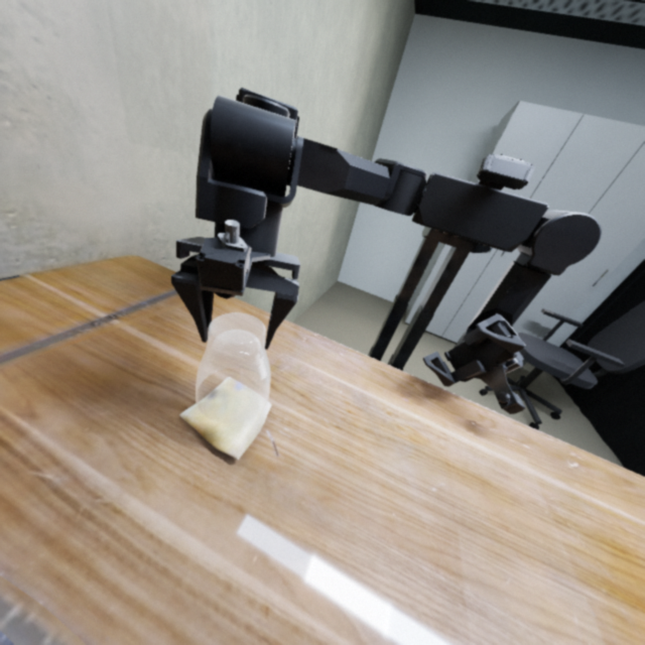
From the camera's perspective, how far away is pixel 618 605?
0.867ft

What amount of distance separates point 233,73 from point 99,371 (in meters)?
0.901

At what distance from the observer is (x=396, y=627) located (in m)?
0.211

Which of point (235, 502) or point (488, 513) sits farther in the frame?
point (488, 513)

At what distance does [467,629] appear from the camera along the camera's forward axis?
0.220 m

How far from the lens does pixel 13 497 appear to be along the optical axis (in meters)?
0.219

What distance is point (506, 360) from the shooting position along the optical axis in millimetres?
404

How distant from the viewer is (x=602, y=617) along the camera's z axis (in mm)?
252

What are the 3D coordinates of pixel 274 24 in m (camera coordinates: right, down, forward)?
(-0.157, -0.977, 0.786)

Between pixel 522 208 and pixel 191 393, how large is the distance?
0.762 meters

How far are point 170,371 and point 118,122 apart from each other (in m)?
0.567

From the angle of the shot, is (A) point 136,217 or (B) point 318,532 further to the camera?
(A) point 136,217

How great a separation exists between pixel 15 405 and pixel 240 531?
302mm

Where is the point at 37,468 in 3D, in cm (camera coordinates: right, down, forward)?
(-28.5, 14.6, 23.9)

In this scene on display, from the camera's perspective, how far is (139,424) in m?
0.296

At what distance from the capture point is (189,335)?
1.468 feet

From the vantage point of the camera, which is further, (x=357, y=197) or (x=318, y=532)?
(x=357, y=197)
